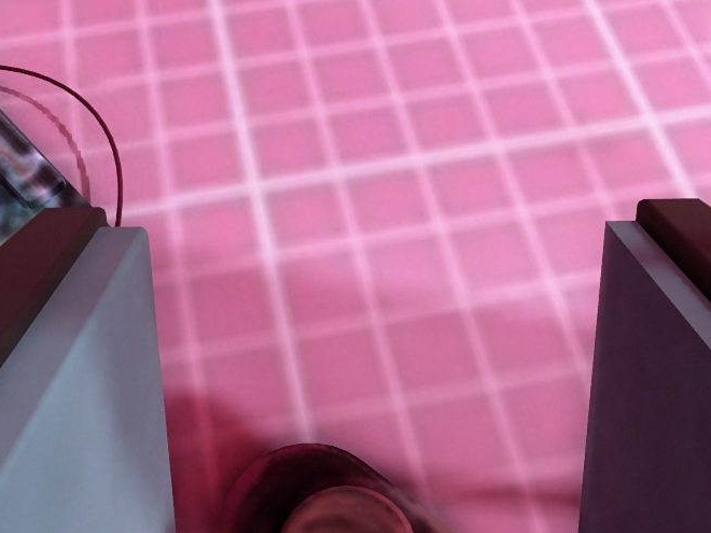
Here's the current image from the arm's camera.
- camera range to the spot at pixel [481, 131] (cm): 11.8
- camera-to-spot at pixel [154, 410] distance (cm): 6.5
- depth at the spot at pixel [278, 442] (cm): 9.7
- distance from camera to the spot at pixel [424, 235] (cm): 11.0
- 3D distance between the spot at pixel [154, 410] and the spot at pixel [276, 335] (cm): 3.9
